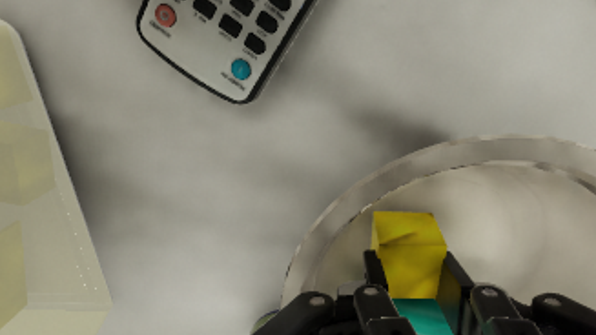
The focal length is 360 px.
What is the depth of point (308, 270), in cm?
13.1
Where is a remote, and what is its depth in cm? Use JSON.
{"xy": [212, 13], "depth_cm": 12.8}
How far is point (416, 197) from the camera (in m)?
0.179
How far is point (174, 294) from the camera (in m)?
0.215
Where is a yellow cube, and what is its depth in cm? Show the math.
Position in the image: (403, 237)
Endpoints: (409, 213), (409, 298)
Span in the image = 298 - 213 = 85 px
True span ≈ 3.9 cm
Distance from the camera = focal length * true span / span in the image = 360 * 3.9 / 85 = 16.5 cm
